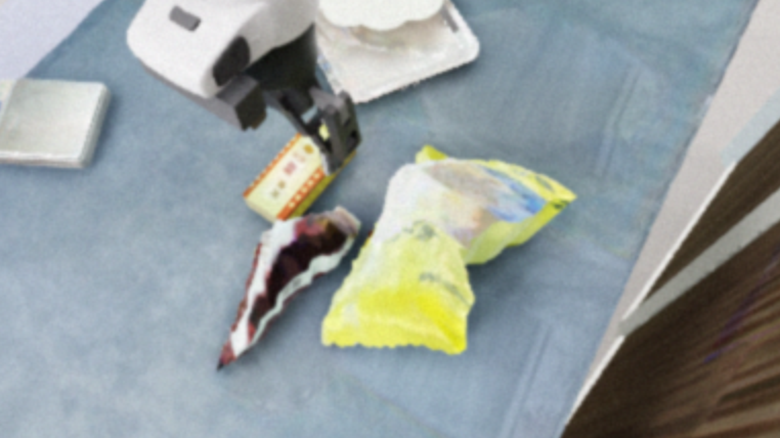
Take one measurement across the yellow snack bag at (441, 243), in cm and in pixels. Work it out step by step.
Actual size ≈ 20.9 cm
Edges: (367, 345), (502, 161)
Size in the image = √((502 − 367)² + (345 − 161)²) = 228 px
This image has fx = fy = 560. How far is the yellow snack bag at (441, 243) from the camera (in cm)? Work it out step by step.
Distance = focal length × actual size / size in the image = 560 × 20.9 / 228 = 51.3 cm
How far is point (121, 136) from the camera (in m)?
0.613
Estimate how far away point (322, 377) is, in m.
0.521
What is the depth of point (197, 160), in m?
0.604
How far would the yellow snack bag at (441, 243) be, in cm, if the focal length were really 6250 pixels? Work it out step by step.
Distance = focal length × actual size / size in the image = 6250 × 20.9 / 228 = 572.9 cm
